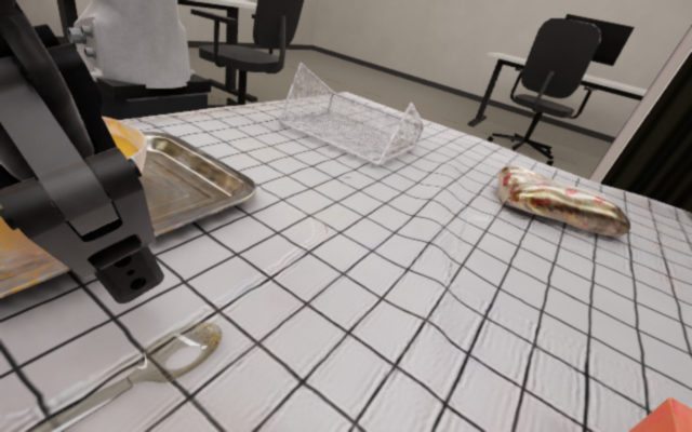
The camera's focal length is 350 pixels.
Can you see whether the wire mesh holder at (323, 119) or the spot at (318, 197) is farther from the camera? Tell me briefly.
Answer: The wire mesh holder at (323, 119), by depth.
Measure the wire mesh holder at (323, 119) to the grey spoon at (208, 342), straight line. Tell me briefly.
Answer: 0.49 m or so.
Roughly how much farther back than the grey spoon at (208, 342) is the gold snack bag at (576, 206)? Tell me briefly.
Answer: by 0.23 m
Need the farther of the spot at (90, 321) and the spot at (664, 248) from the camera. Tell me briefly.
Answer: The spot at (664, 248), by depth.
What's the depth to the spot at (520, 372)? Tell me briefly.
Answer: Its depth is about 0.24 m.
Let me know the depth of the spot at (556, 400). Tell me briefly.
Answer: The spot at (556, 400) sits about 0.23 m away.
